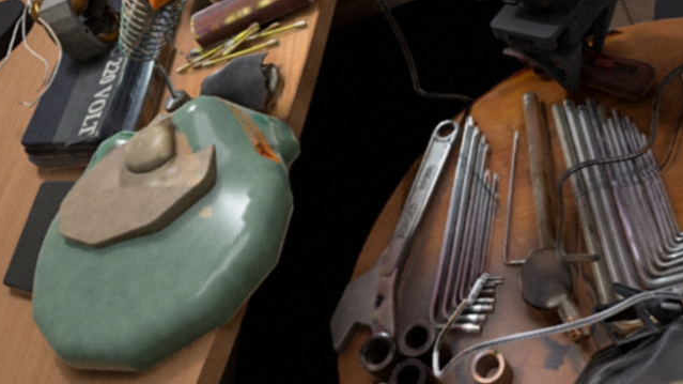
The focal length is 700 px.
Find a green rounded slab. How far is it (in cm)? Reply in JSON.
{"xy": [197, 219], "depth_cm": 43.7}
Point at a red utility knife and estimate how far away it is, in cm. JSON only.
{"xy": [605, 74], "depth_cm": 61.9}
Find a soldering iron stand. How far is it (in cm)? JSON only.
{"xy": [170, 107], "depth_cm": 55.5}
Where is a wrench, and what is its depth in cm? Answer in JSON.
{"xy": [363, 296], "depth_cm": 58.3}
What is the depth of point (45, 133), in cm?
58.7
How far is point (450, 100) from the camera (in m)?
1.29
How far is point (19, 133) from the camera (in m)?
0.68
